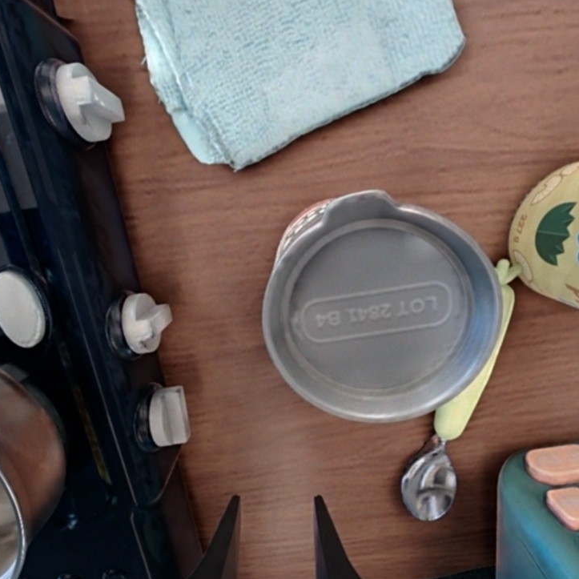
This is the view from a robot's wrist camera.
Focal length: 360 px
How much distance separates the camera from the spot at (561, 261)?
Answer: roughly 14.5 cm
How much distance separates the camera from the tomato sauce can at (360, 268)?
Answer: roughly 10.6 cm
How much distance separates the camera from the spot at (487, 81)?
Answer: roughly 16.3 cm
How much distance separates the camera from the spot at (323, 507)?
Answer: roughly 12.0 cm
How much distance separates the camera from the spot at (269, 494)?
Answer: roughly 21.7 cm
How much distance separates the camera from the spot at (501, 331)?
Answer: roughly 17.6 cm
